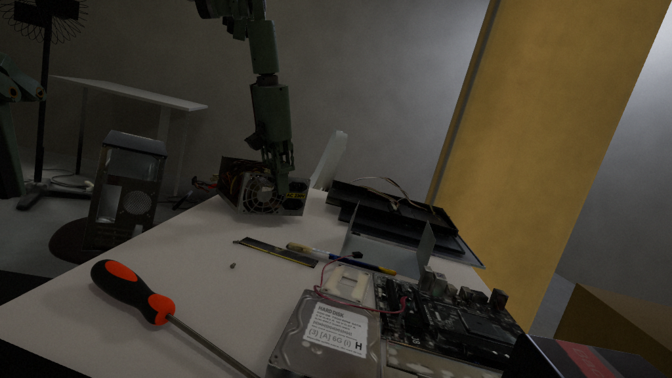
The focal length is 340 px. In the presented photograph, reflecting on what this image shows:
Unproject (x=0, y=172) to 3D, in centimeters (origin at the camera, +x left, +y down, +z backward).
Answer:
(17.9, -0.9, -18.2)

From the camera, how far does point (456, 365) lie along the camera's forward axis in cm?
39.1

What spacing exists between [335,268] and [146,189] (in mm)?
813

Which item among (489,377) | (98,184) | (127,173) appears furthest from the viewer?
(127,173)

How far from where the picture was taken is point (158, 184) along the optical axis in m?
1.104

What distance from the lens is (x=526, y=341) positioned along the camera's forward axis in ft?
0.699

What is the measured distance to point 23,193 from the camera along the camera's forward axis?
0.196m

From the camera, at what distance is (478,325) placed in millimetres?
485

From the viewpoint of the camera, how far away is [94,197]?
1027 mm

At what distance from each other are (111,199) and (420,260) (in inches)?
47.63

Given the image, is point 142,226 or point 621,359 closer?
point 621,359

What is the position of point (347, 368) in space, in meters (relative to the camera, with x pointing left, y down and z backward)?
(-0.011, 0.166, -0.316)

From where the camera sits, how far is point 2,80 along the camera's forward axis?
0.179 m

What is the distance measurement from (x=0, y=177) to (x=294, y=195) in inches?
21.01

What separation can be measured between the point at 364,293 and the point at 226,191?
1.294 feet

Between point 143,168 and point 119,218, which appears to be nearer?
point 119,218

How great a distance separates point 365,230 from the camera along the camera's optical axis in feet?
2.637

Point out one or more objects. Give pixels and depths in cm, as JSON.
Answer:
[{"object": "computer case", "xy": [113, 200], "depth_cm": 131.0}, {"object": "red data cable", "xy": [359, 254], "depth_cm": 59.9}]
